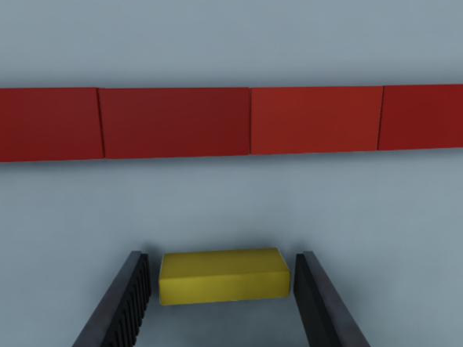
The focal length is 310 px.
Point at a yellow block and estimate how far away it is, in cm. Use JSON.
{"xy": [213, 265], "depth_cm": 13.8}
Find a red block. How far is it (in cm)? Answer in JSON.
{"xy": [322, 110], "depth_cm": 12.7}
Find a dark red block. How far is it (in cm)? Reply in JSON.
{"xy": [169, 110], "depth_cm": 12.1}
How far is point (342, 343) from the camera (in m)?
0.090
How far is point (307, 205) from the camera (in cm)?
15.2
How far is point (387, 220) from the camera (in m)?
0.158
